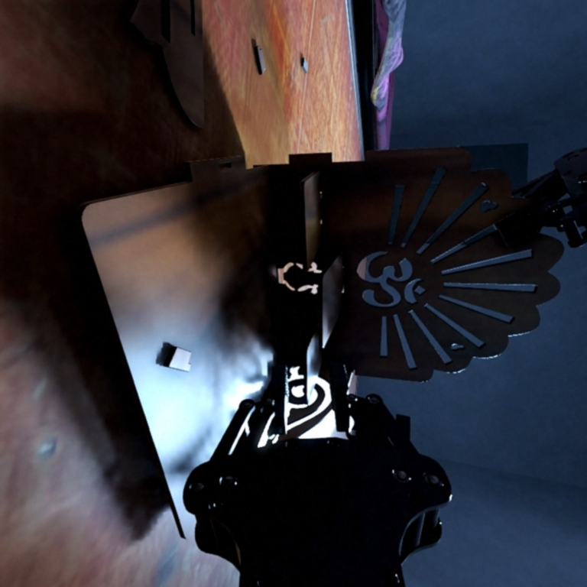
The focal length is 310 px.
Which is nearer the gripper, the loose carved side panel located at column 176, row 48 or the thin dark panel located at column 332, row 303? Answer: the thin dark panel
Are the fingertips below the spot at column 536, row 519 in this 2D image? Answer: no
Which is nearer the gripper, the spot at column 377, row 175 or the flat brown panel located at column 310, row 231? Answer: the flat brown panel located at column 310, row 231
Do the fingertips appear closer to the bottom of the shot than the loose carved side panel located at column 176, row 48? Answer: yes
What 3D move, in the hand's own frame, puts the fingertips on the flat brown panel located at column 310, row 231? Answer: 0.1 inches right, 2.6 inches up, 2.7 inches forward
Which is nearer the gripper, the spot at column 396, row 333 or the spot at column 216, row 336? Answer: the spot at column 216, row 336
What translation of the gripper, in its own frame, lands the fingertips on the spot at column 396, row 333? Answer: 3.2 inches right, 1.2 inches down, 3.8 inches forward
